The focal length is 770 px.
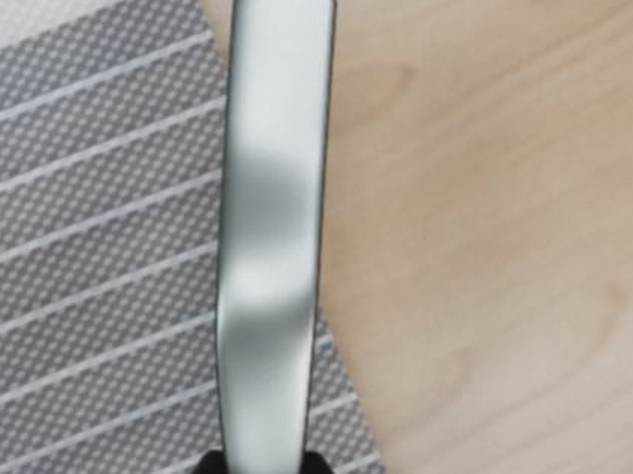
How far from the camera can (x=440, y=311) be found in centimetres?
15.6

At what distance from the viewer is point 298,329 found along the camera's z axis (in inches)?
3.80

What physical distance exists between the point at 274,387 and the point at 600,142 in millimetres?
95

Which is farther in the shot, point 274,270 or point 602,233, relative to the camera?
point 602,233

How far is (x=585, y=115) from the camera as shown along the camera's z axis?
157 mm

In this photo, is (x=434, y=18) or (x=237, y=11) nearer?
(x=237, y=11)

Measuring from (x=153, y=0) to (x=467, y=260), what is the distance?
0.263ft

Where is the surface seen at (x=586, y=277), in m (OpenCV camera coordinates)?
(0.054, 0.008, 0.158)

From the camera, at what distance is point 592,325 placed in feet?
0.52

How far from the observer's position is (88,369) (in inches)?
5.84

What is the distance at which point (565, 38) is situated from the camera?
156 mm

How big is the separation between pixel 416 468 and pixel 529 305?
0.04 m

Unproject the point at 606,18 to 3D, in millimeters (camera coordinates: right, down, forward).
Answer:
(58, -44, 157)

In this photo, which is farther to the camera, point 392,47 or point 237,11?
point 392,47

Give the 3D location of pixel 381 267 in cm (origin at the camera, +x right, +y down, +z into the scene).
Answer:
(1.3, 0.6, 15.5)

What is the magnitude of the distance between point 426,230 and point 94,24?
7.7 cm

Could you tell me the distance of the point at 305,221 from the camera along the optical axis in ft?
0.33

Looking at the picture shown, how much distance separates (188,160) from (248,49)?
0.163 ft

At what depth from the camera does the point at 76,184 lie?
0.15 m

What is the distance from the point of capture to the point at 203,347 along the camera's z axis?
5.91 inches
